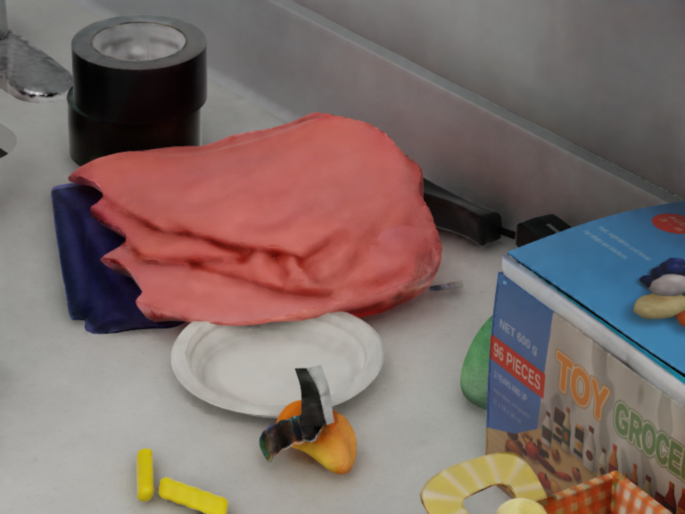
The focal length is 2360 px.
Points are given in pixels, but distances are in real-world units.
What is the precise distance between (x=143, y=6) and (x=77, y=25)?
7.3 centimetres

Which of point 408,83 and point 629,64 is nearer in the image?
point 629,64

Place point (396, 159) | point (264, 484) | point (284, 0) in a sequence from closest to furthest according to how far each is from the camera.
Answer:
point (264, 484) → point (396, 159) → point (284, 0)

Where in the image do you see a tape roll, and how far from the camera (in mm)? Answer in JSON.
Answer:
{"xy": [113, 69], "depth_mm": 1927}

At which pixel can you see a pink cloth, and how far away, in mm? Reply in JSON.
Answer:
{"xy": [223, 208], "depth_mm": 1817}

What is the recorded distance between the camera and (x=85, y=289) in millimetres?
1795

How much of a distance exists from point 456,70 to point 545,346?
463mm

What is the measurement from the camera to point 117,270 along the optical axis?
1791 mm

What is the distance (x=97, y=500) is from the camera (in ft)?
5.166

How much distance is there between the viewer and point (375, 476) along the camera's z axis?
1.602 m

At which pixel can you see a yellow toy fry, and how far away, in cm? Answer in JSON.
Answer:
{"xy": [196, 499], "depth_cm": 156.1}

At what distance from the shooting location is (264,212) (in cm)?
180.4

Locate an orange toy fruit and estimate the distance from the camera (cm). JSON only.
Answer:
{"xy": [335, 445], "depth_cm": 159.5}

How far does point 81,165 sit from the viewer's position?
6.529ft

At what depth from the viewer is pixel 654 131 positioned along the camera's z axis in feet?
5.726

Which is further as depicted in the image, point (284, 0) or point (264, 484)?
point (284, 0)

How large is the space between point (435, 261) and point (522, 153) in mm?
134

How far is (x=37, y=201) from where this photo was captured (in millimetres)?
1941

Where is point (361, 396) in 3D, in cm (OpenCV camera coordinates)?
(1.4, 10.0, 169.0)

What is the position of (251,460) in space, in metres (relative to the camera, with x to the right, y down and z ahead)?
(-0.062, 0.139, 1.618)

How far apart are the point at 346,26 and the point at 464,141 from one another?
172 millimetres
